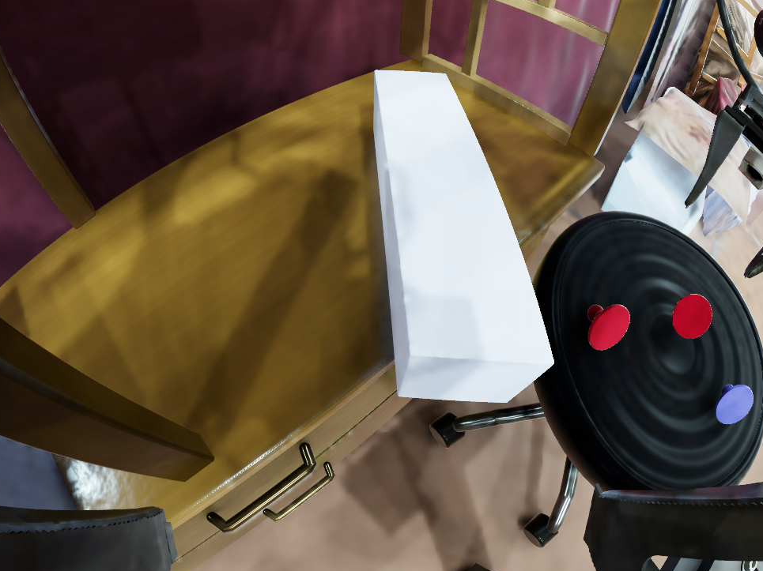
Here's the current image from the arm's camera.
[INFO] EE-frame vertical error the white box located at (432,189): up by 10.5 centimeters
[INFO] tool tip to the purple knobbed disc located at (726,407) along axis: 15.8 centimeters
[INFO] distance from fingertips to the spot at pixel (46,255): 33.5 centimeters
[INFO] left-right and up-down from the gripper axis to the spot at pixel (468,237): right by 4.2 centimeters / up by 7.8 centimeters
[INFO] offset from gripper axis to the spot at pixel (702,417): right by 30.2 centimeters / down by 5.7 centimeters
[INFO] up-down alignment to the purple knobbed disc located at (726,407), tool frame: down by 4.6 centimeters
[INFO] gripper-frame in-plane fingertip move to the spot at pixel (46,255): left by 27.3 centimeters / up by 8.8 centimeters
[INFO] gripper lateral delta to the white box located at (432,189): right by 2.8 centimeters
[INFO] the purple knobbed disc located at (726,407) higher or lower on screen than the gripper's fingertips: higher
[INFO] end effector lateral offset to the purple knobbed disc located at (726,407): right by 31.3 centimeters
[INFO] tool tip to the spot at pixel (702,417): 35.6 centimeters
